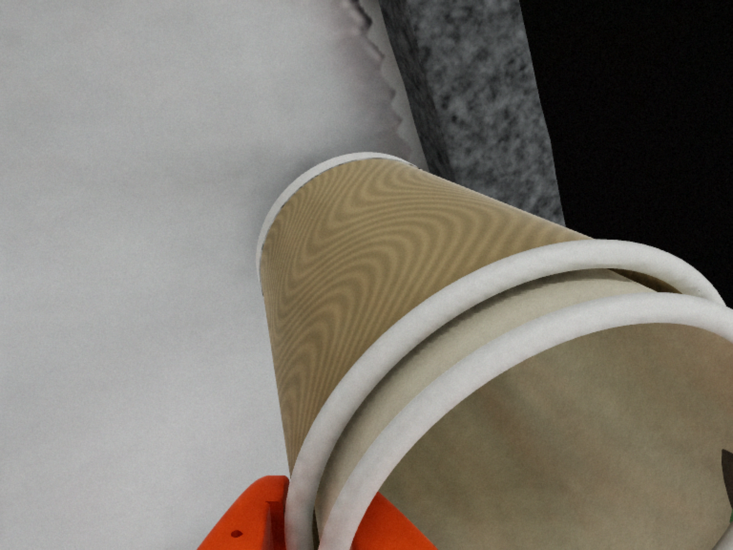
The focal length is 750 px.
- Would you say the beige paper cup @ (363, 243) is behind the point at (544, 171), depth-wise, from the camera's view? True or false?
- False.
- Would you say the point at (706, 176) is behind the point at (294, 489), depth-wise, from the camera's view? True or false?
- True.
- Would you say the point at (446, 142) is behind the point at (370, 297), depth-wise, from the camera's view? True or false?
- True.
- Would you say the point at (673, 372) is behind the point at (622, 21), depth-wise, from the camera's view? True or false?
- False.
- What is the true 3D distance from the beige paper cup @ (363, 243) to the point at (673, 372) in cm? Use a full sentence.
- The distance separating the beige paper cup @ (363, 243) and the point at (673, 372) is roughly 6.2 centimetres.
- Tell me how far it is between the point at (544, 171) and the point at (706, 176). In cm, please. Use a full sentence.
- Taking depth into account, the point at (544, 171) and the point at (706, 176) are 122.7 centimetres apart.
